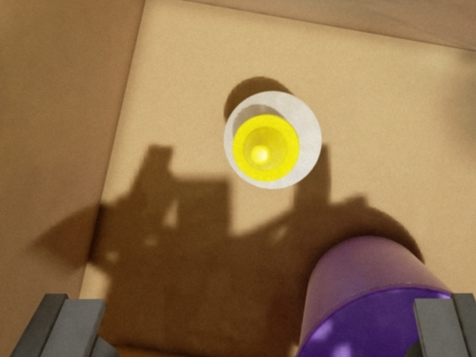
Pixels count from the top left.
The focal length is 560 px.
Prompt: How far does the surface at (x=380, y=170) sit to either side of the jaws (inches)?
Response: right by 2.0

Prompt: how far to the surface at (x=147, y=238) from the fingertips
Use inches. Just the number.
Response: 7.2

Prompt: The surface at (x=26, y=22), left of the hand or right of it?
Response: left

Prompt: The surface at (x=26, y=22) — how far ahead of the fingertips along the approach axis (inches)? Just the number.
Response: 3.2

